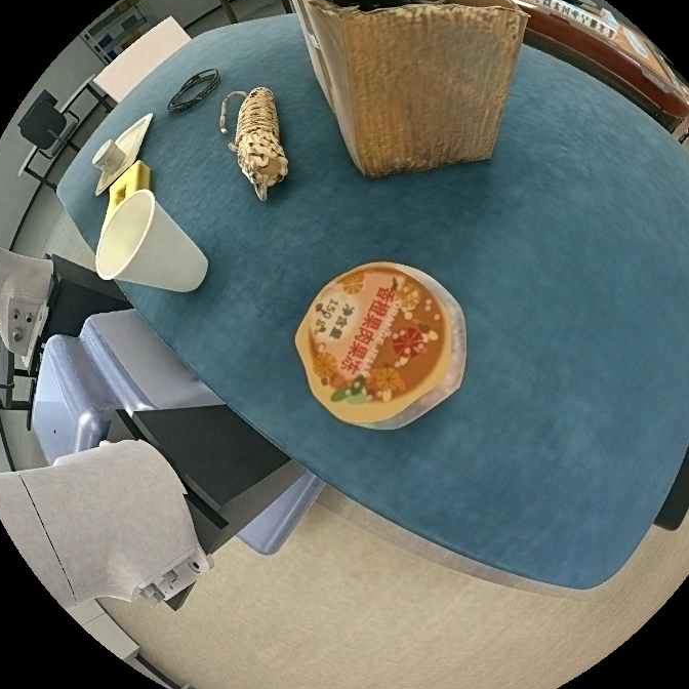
### If I'm looking through this camera, how far away is the black cable at x=198, y=78? Roughly is fine.
I'd estimate 32cm.

### Please tell me the depth of the white paper cup at x=134, y=253 as seen from the camera. Roughly is fine.
Roughly 14cm.

### Depth reading at the cardboard box at x=421, y=92? Roughly is fine.
Around 13cm.

### Which of the spot at pixel x=258, y=465 or the spot at pixel x=422, y=33 is the shorter distance from the camera?
The spot at pixel x=422, y=33 sits closer.

### From where the camera is, is the orange jelly cup at x=380, y=357 the more distant one compared to the spot at pixel x=345, y=499? Reply YES or NO.
NO

### Tell me if the spot at pixel x=430, y=53 is beyond 6.6cm from the camera. Reply YES or NO.
YES

### distance camera the spot at pixel x=449, y=39
Roughly is fine.
Close to 8cm.

### Estimate the distance between the camera and the spot at pixel x=579, y=521. Roughly is fine.
It's about 15cm away.

